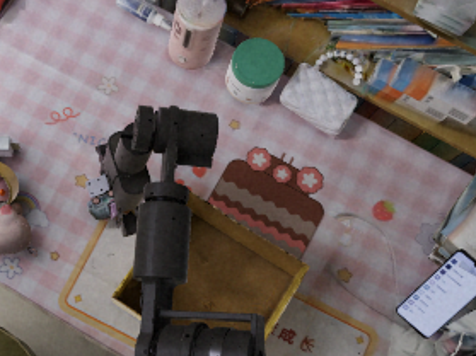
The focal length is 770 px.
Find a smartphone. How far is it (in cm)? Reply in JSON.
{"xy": [437, 290], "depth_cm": 125.9}
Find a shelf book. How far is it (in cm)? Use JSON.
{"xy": [379, 40], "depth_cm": 131.6}
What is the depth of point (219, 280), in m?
1.320
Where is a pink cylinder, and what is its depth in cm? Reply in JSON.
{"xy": [202, 21], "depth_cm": 127.7}
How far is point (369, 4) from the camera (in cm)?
124.8
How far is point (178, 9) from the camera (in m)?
1.282
